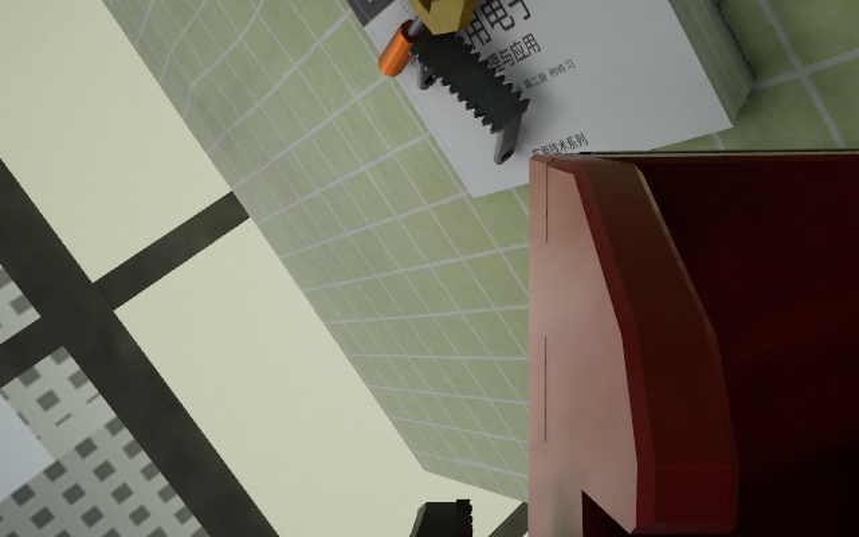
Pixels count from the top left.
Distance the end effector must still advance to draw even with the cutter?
28.0cm forward.

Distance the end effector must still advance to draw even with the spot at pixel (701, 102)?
19.9cm forward.

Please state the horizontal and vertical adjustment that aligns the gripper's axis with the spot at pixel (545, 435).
Shift 3.3cm left and 1.5cm up.

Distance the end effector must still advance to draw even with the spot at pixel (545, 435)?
0.7cm forward.

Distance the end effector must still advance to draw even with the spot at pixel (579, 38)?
23.4cm forward.

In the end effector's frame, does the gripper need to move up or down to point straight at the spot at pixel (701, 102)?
Move up.

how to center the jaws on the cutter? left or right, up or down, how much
Correction is 3.9cm left and 3.6cm up.

